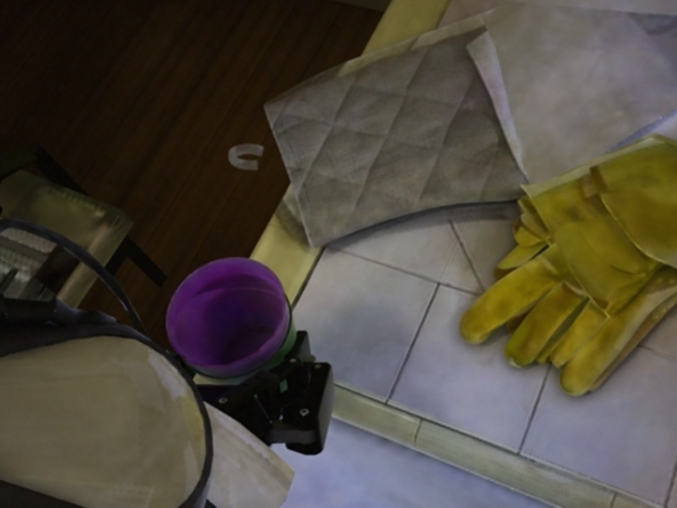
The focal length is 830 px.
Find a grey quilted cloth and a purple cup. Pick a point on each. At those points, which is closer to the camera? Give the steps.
Grey quilted cloth: pixel (452, 134), depth ≈ 73.6 cm
Purple cup: pixel (211, 335), depth ≈ 58.0 cm
Compare the depths: 58.0 < 73.6
Answer: purple cup
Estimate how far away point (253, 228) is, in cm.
183.5
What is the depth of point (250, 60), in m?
2.083
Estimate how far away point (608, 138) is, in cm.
72.6
